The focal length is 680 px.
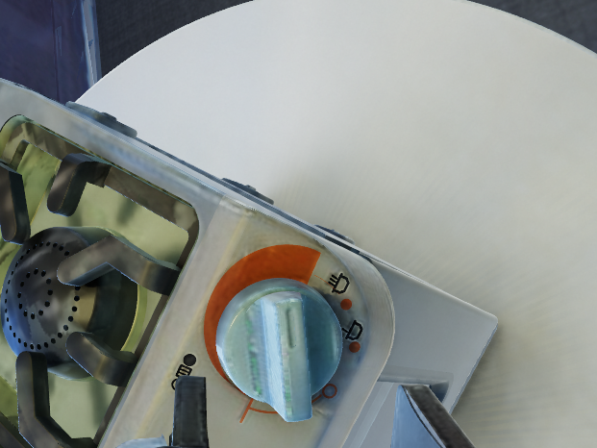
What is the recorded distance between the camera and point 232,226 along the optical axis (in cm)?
22.3

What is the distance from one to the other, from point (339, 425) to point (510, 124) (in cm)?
38.7

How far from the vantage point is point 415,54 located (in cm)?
62.3

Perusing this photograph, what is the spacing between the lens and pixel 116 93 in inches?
31.09

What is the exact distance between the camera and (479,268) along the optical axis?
0.557 metres

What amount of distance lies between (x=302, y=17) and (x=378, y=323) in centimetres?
50.3

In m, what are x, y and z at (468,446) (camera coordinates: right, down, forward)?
(0.032, 0.043, 0.139)

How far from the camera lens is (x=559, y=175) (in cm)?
54.7

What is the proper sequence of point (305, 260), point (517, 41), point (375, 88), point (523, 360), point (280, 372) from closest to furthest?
point (280, 372)
point (305, 260)
point (523, 360)
point (517, 41)
point (375, 88)

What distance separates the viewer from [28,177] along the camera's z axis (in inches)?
11.86

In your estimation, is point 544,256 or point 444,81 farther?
point 444,81

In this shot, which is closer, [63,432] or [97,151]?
[63,432]

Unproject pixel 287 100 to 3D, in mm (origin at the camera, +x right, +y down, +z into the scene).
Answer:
(-12, -119, 675)

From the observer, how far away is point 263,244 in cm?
22.4

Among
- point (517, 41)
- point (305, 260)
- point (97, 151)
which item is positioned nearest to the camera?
point (305, 260)

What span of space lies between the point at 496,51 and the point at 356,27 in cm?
13.2

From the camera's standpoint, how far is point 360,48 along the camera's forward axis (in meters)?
0.650

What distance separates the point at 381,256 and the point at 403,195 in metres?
0.054

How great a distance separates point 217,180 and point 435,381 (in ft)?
0.703

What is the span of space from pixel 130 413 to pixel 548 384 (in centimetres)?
37.6

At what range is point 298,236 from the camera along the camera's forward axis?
22.6cm

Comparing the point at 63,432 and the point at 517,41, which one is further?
the point at 517,41

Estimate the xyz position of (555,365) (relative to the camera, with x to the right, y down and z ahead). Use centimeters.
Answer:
(17.9, 10.1, 51.8)
